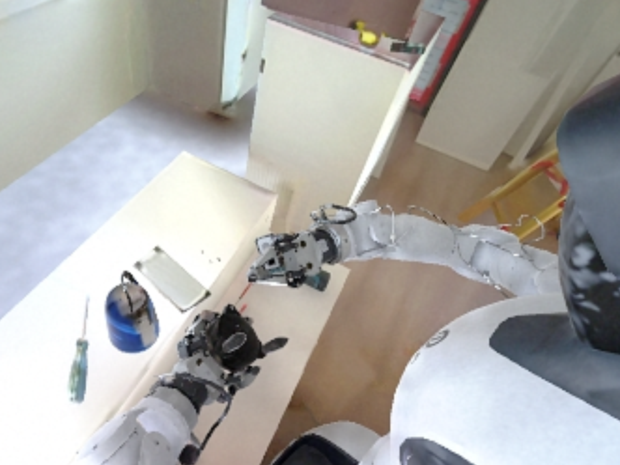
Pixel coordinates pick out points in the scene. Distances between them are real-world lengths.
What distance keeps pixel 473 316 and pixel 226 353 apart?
13.23 inches

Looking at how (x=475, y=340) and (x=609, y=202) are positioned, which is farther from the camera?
(x=475, y=340)

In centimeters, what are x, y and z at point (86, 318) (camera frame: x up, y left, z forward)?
(-16.8, 43.4, 70.4)

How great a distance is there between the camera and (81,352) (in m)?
0.65

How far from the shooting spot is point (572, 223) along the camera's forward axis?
327 mm

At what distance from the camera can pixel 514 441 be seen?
364 millimetres

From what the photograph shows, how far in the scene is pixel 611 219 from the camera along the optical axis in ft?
0.96

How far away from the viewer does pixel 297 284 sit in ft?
2.17

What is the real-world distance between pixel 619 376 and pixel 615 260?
0.12m

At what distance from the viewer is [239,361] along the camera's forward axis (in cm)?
58.2

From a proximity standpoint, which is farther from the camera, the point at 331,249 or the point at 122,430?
the point at 331,249

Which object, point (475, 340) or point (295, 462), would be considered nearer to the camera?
point (475, 340)

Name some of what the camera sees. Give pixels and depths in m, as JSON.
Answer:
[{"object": "green handled screwdriver", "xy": [75, 398], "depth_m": 0.592}, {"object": "grey rectangular slab", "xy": [163, 275], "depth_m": 0.809}, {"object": "blue rounded cylinder", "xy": [126, 320], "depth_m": 0.620}]

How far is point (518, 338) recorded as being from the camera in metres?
0.44

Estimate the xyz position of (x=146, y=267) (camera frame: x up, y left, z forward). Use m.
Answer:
(-0.080, 0.356, 0.810)

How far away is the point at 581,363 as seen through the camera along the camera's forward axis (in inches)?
15.00

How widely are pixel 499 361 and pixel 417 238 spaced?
1.218 feet
